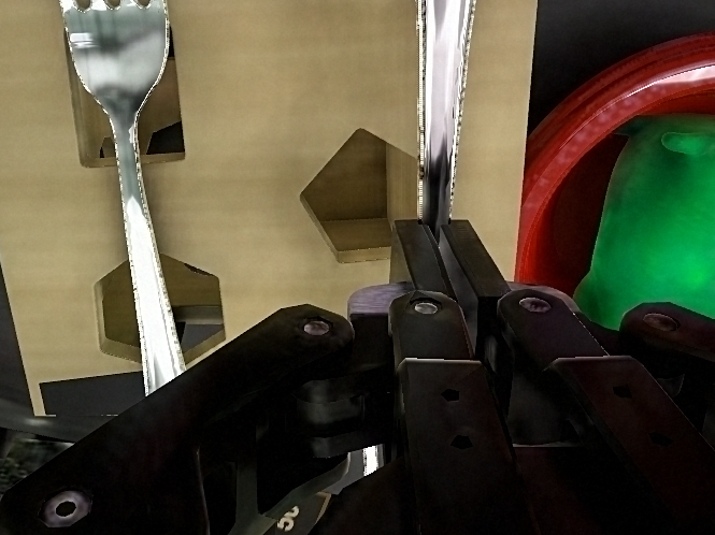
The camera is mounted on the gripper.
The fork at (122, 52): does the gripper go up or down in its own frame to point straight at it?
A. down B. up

B

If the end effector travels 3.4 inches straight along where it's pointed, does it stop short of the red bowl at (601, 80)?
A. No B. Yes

B

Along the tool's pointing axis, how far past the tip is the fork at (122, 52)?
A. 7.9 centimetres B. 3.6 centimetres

B

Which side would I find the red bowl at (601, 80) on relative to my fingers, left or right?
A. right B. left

A

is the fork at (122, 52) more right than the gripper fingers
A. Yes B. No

B

